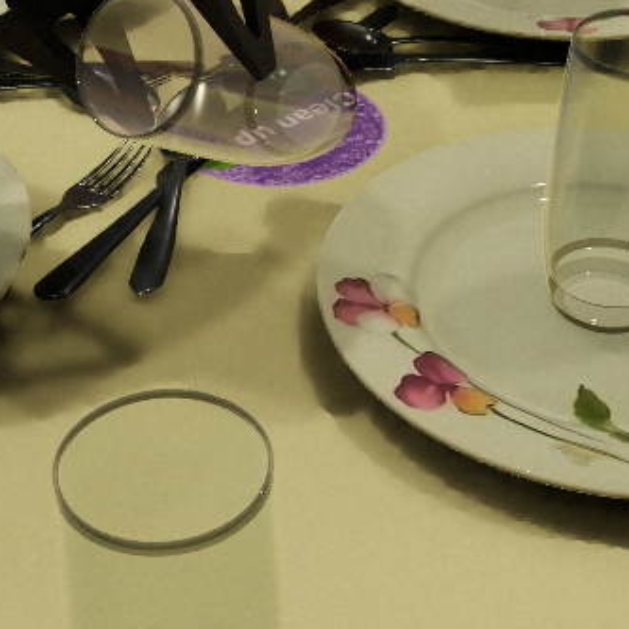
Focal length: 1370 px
[request] quick q: the surface at [363, 276] under 270 millimetres from the cam? Return JSON.
[reply] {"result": false}
[request] quick q: the steel spoon at [346, 34] under 1000 millimetres from the cam? Return JSON.
[reply] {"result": true}
[request] quick q: the surface at [61, 272] under 1200 millimetres from the cam? Return JSON.
[reply] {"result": true}
[request] quick q: the surface at [36, 259] under 980 millimetres from the cam? Return JSON.
[reply] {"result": true}
[request] quick q: the surface at [14, 34] under 1200 millimetres from the cam? Return JSON.
[reply] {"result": true}
[request] quick q: the surface at [308, 441] under 300 millimetres from the cam? Return JSON.
[reply] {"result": false}
